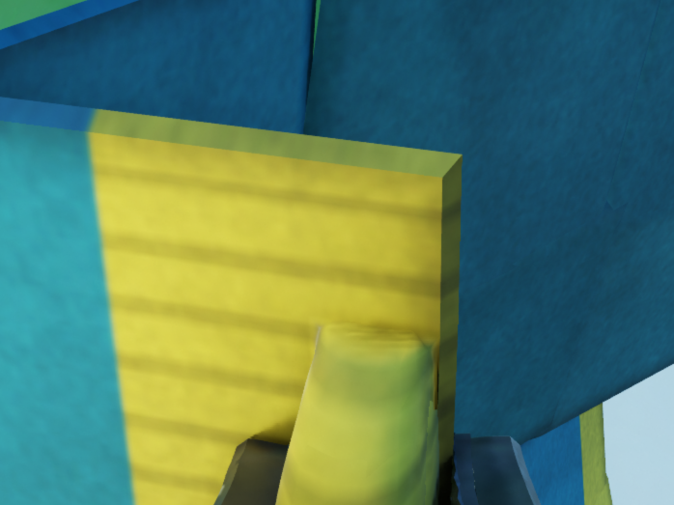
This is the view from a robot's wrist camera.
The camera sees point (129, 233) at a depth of 131 mm.
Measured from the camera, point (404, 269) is 125 mm away.
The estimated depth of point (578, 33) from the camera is 260 mm.
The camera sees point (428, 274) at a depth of 124 mm.
